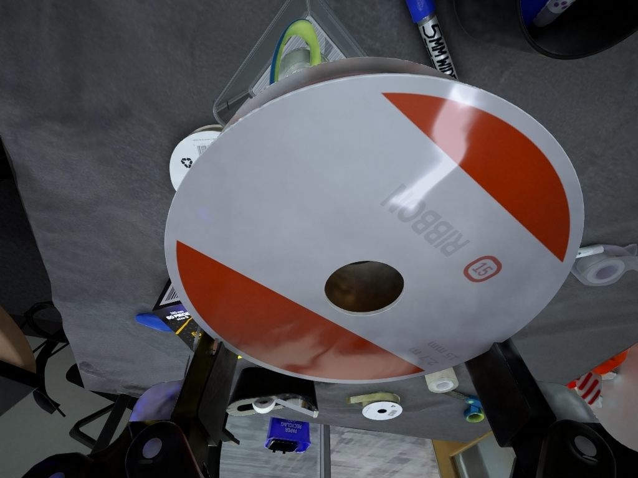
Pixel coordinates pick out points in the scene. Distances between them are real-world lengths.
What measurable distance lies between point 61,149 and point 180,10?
0.18m

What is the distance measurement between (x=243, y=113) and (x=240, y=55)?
0.22 meters

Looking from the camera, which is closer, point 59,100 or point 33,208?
point 59,100

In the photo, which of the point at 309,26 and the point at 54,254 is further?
the point at 54,254

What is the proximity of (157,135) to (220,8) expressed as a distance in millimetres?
128

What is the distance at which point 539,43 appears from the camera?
190 millimetres

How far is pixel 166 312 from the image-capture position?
36.6 centimetres

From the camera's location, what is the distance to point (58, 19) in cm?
23.1

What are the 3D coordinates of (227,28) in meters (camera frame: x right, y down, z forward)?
(-0.075, -0.171, 0.240)

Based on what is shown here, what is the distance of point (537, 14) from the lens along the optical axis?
0.626 ft

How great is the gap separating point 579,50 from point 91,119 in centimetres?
38.1

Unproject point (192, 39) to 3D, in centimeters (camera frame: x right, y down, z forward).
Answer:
(-10.5, -16.5, 24.4)

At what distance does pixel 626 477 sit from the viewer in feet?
0.22

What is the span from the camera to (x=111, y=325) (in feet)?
1.56

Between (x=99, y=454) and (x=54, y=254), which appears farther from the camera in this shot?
(x=54, y=254)

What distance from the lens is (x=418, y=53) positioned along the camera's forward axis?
250 millimetres

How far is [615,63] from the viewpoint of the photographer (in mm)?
254
